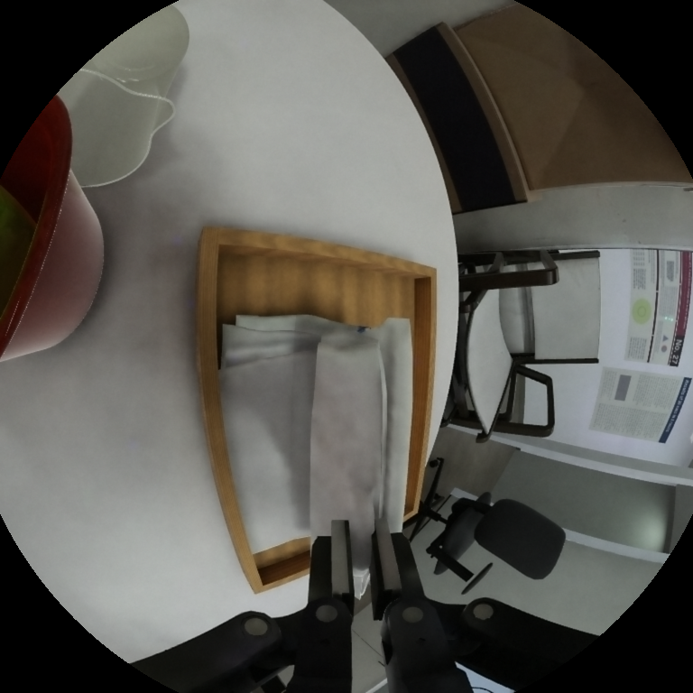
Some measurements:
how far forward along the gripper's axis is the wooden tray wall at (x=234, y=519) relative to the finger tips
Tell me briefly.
Something like 27 millimetres.
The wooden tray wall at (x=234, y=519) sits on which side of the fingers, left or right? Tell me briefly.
left
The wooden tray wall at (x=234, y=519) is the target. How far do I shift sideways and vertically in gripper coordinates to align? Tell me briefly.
It's 67 millimetres left and 25 millimetres down.
